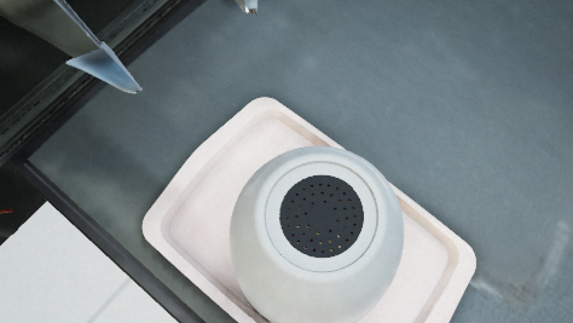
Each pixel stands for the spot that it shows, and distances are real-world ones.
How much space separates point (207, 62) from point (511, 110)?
264mm

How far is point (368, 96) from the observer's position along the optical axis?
0.444 metres

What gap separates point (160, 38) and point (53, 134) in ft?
0.391

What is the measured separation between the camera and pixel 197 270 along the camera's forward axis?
0.387 meters

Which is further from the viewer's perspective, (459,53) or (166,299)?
(459,53)

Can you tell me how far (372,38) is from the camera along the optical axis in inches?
18.17

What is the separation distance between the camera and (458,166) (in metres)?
0.423

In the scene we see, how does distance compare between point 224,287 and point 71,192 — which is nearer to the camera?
point 224,287

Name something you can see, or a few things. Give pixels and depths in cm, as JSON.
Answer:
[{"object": "container", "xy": [291, 284], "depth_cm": 29.0}]

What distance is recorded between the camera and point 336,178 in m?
0.304

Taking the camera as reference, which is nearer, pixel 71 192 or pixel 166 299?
pixel 166 299

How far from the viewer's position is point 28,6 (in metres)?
0.203

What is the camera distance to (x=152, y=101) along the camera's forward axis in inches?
17.49

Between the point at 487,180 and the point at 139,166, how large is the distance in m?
0.281

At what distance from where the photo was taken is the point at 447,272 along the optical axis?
38.9 cm

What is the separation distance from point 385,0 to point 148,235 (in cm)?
28.9

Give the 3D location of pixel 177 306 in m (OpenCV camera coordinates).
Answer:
(-0.080, 0.107, 0.392)

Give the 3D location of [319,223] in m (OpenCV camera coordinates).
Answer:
(0.019, 0.035, 0.296)
